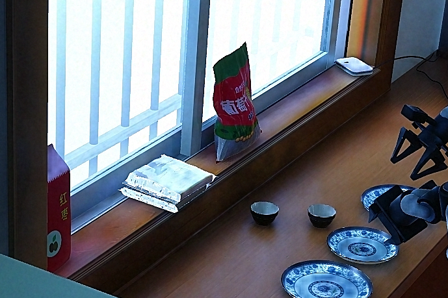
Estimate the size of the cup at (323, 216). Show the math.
Real span ≈ 5.8 cm
Opposite edges: (307, 213), (334, 218)
Apparent span = √((334 - 307)² + (218 - 213)²) = 27 px
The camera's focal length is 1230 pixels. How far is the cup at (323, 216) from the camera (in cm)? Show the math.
Distance from the camera = focal length × real span / apparent span = 1230 × 5.8 / 27 = 264.2 cm
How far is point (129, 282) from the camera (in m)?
2.360
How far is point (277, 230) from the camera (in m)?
2.601
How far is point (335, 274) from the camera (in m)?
2.436
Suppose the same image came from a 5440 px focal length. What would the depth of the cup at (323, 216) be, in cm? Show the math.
Distance from the camera = focal length × real span / apparent span = 5440 × 5.8 / 27 = 1168.6 cm
